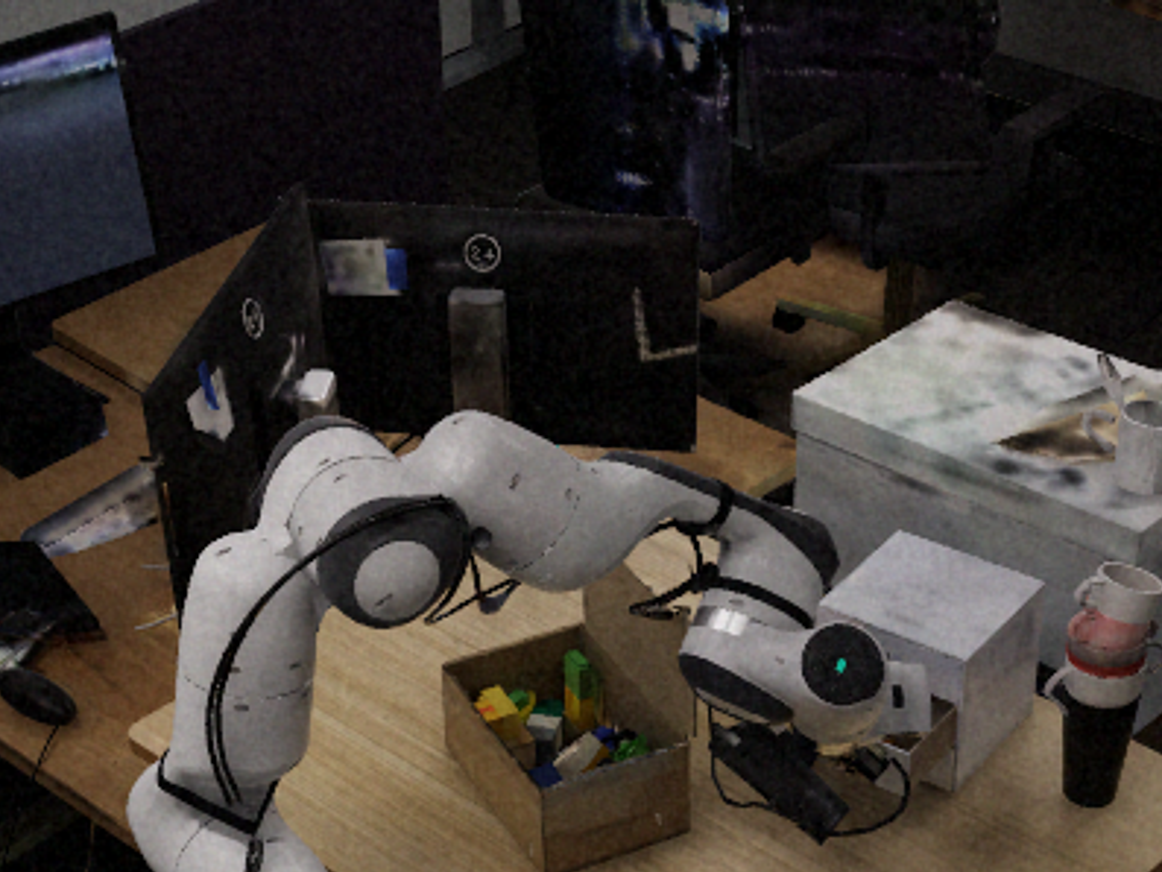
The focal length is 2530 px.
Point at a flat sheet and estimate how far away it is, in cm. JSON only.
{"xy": [1055, 414], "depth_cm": 298.7}
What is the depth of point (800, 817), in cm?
224.6
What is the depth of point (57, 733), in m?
3.014
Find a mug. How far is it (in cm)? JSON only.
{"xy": [1154, 449], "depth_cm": 279.7}
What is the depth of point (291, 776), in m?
2.575
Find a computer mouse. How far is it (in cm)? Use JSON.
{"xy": [21, 686], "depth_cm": 303.4}
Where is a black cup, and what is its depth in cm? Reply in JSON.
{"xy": [1099, 756], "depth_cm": 242.6}
